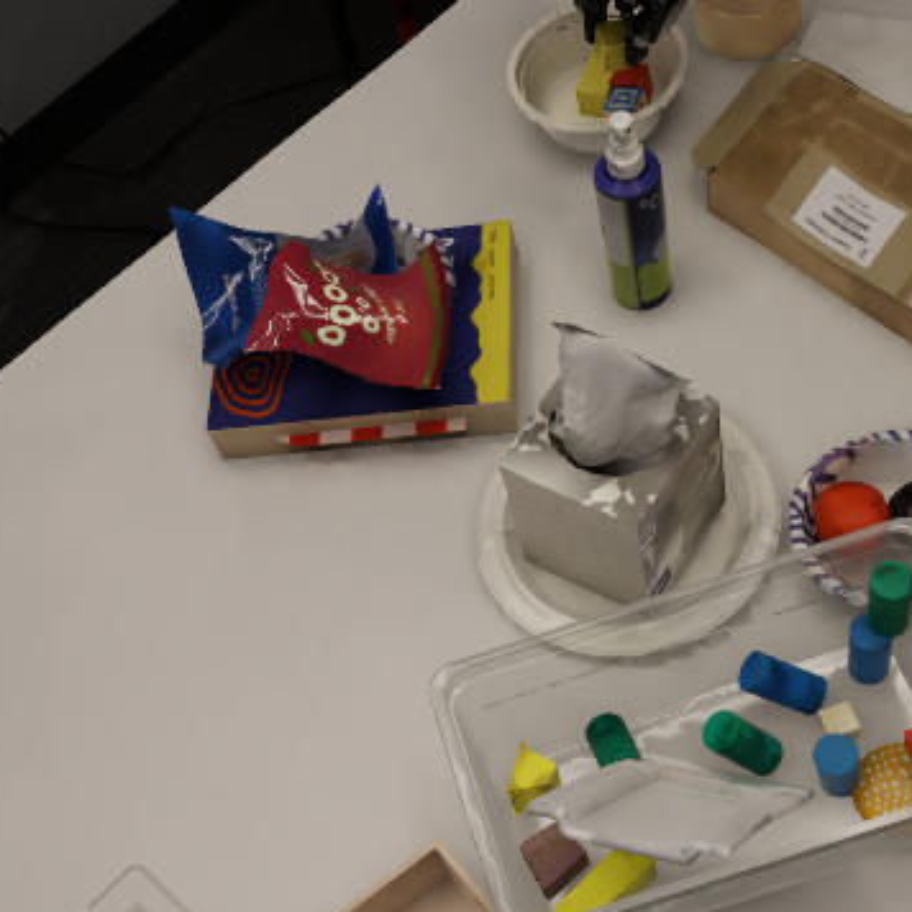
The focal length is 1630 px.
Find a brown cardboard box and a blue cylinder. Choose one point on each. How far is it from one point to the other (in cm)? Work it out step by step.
Brown cardboard box: pixel (874, 229), depth ~ 125.2 cm
Blue cylinder: pixel (808, 685), depth ~ 109.9 cm
Offset across the image ~ 35.1 cm
Depth offset = 125.2 - 109.9 = 15.3 cm
Total distance = sqrt(offset across the image**2 + depth offset**2) = sqrt(35.1**2 + 15.3**2) = 38.3 cm
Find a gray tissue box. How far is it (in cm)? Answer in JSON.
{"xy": [631, 508], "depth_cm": 107.7}
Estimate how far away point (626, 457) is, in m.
1.10
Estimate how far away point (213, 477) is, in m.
1.31
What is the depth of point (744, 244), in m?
1.34
